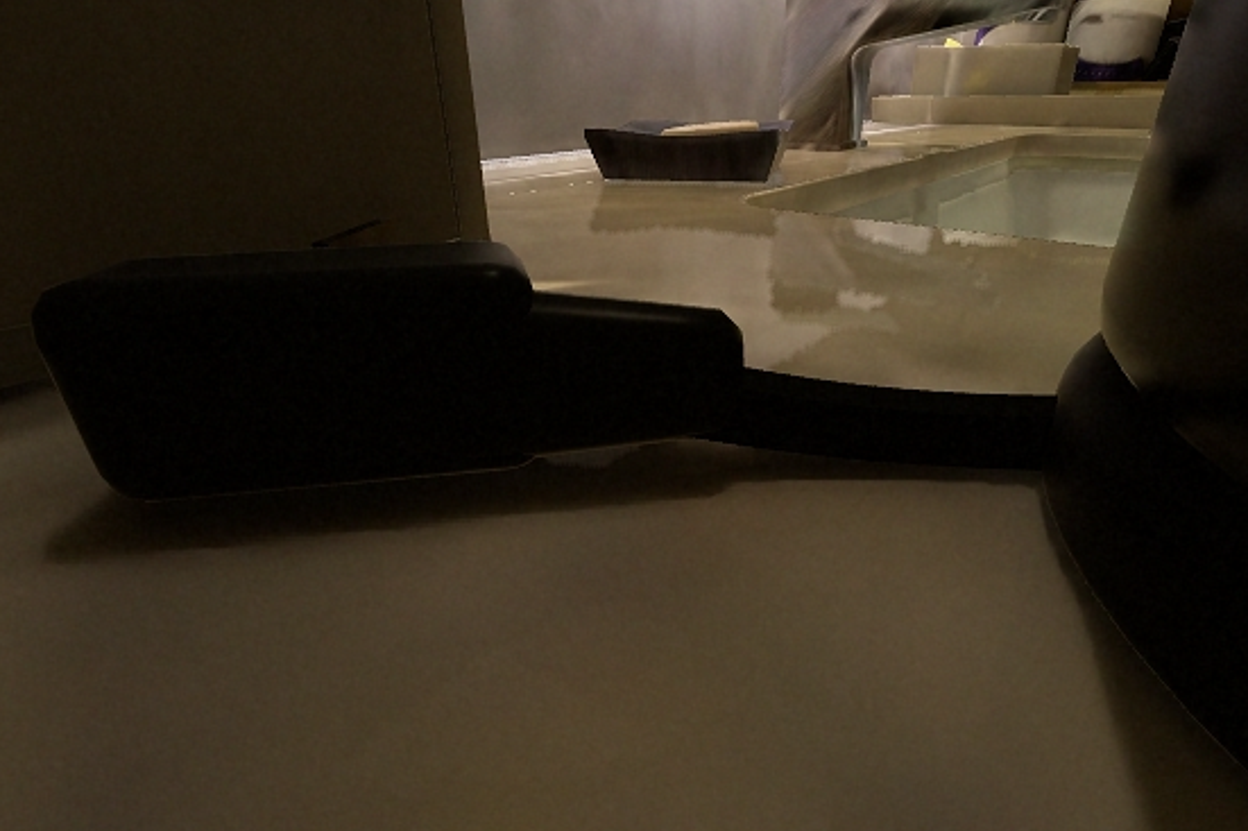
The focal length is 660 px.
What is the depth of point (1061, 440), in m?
0.066
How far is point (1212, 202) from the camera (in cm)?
4.6
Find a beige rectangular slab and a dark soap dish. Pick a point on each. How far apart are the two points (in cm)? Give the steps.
Beige rectangular slab: at (975, 114), depth ≈ 68.9 cm
Dark soap dish: at (637, 161), depth ≈ 30.2 cm
Offset across the image ≈ 38.9 cm
Depth offset = 68.9 − 30.2 = 38.7 cm
Straight-line distance = √(offset across the image² + depth offset²) = √(38.9² + 38.7²) = 54.9 cm
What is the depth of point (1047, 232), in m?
0.580
